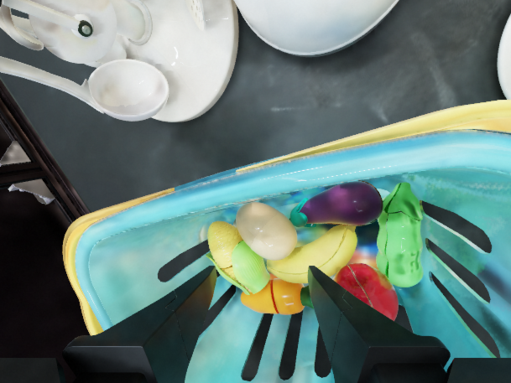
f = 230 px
distance from fingertips to the toy food at pixel (281, 244) (cm) = 4
fingertip proximity the toy ladle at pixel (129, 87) or the purple eggplant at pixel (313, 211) = purple eggplant
the green vegetable at pixel (403, 257) fingertip range (cm) = 10
gripper translation to the spot at pixel (492, 54) (cm) = right by 14, up by 12, forward by 5
the spot at pixel (44, 140) lateral side relative to the gripper = left
EE-frame delta to the spot at pixel (289, 292) (cm) = right by 2, down by 6, forward by 4
